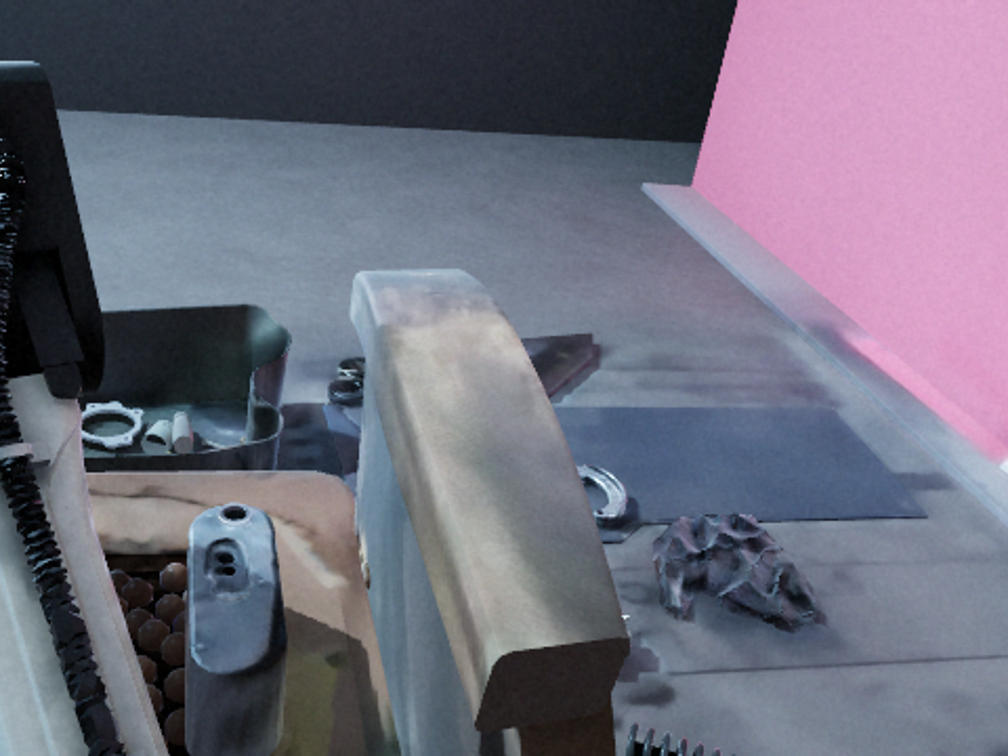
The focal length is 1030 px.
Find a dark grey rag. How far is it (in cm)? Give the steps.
Location: (694, 553)
Edges: (653, 559), (797, 573)
Apparent span = √((797 - 653)² + (573 - 559)²) = 145 px
Physical span ≈ 20.9 cm
Distance from the camera = focal length · physical span / apparent span = 1030 · 20.9 / 145 = 148.5 cm
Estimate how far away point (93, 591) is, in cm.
32.8
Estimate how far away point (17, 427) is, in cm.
33.0
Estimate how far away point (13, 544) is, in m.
0.321
